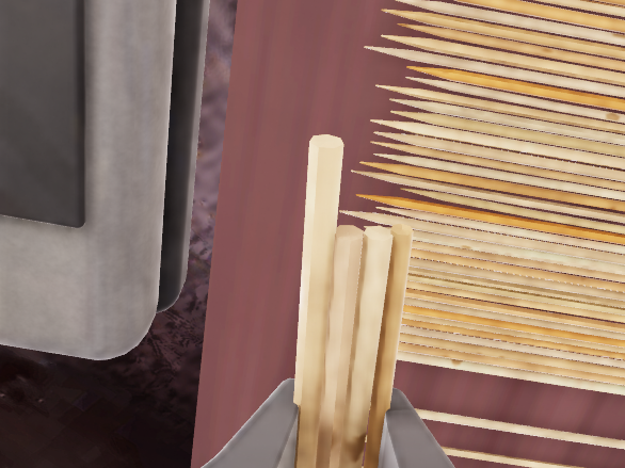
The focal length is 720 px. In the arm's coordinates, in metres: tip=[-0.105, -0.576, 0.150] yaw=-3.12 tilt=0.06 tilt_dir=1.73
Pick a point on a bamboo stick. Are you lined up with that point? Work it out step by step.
Bamboo stick: at (569, 240)
Spot straight below the gripper: (360, 94)
Gap right in the image ≈ 0.084 m
Gap up in the image ≈ -0.049 m
Image right, in the arm's axes = (cos(yaw), sin(yaw)) = (cos(-3.12), sin(-3.12)) = (-1.000, -0.022)
Image up, in the arm's axes = (-sin(yaw), cos(yaw)) = (0.022, -1.000)
Move = gap right × image right + gap up × image up = 0.084 × (-1.000, -0.022) + (-0.049) × (0.022, -1.000) = (-0.085, 0.047) m
Goal = tip + move = (-0.105, -0.576) + (-0.085, 0.047) = (-0.190, -0.529) m
Length of the move = √((-0.085)² + 0.047²) = 0.097 m
Lined up (within 0.02 m)? 0.097 ≥ 0.02, so no
